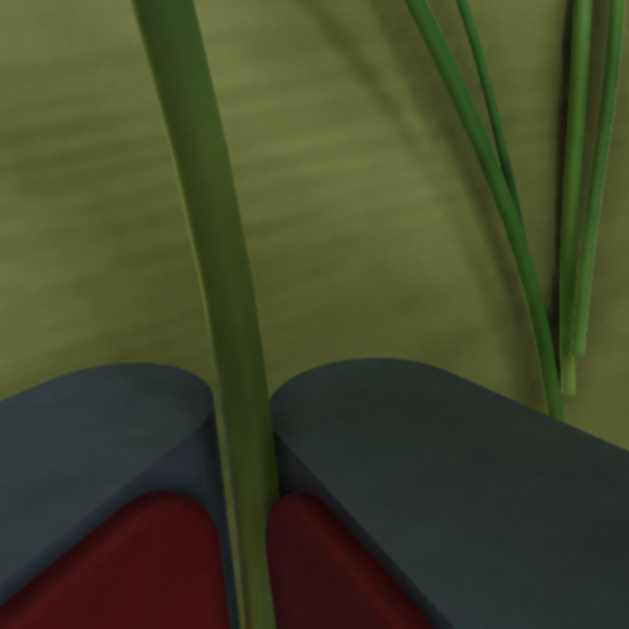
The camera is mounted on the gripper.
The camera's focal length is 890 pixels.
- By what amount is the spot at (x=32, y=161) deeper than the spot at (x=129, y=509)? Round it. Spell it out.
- five inches
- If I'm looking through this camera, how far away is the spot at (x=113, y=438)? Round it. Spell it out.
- three inches
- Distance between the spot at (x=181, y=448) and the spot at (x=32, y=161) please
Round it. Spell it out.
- five inches
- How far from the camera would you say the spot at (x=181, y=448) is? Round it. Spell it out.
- three inches
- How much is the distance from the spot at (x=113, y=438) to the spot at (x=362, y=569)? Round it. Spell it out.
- one inch
